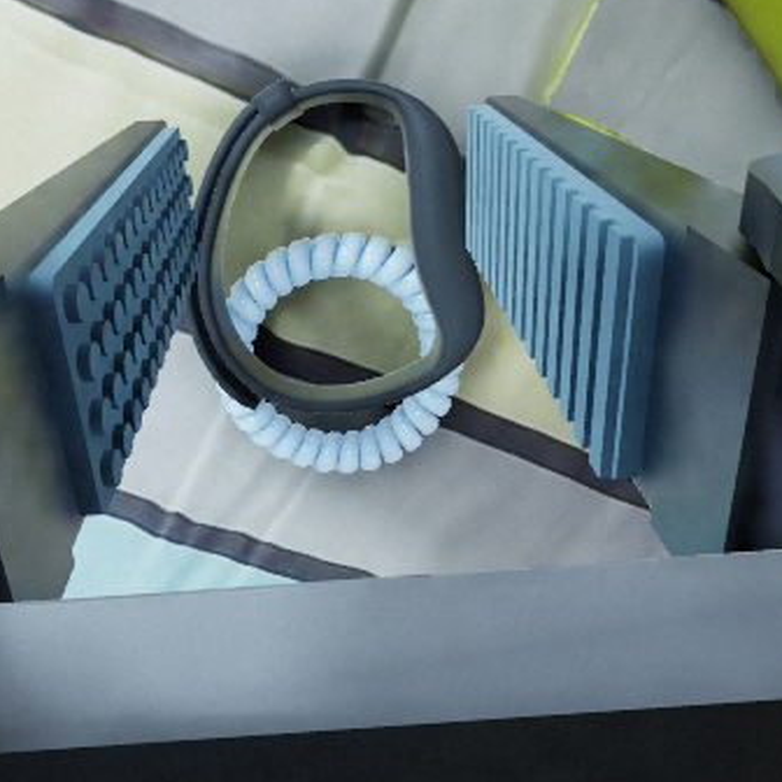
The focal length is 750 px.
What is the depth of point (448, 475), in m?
0.183
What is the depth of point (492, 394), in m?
0.177
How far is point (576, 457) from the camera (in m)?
0.182
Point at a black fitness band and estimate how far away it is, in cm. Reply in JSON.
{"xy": [457, 326], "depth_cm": 13.8}
